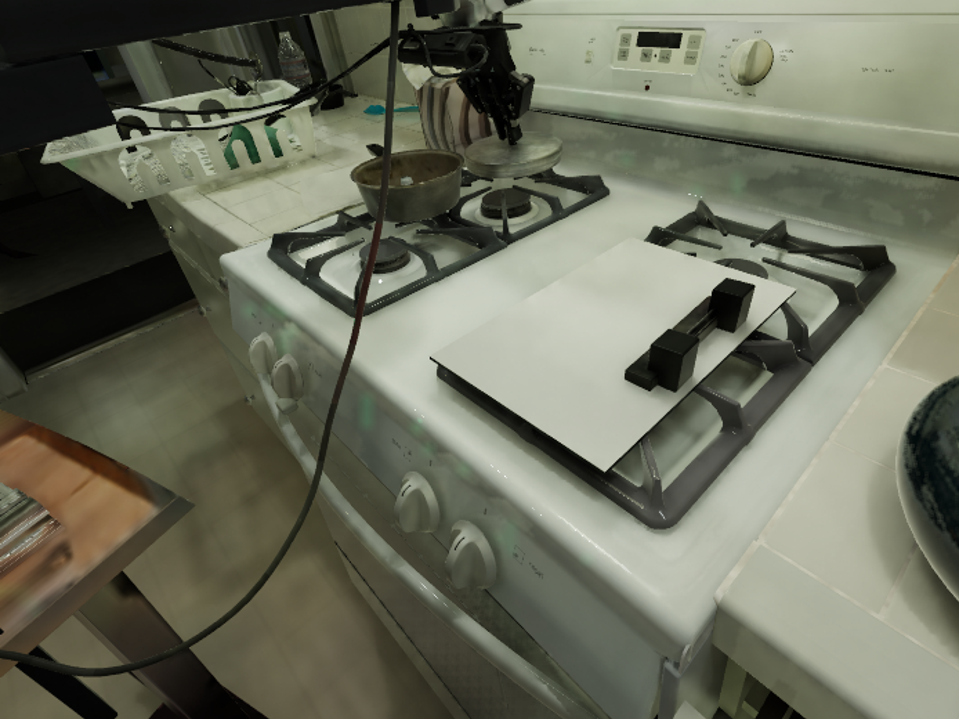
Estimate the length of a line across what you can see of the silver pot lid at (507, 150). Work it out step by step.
Physical size ≈ 15.2 cm
Edge pixels: (466, 150), (563, 150)
Size in pixels = 563 − 466 = 97 px
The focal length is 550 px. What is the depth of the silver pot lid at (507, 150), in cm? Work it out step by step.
Distance from the camera = focal length × physical size / size in pixels = 550 × 15.2 / 97 = 86.2 cm
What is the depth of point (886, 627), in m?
0.30
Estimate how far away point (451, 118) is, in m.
0.98
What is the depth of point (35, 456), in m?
0.56
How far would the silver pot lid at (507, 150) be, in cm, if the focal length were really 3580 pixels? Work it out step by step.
Distance from the camera = focal length × physical size / size in pixels = 3580 × 15.2 / 97 = 561.0 cm
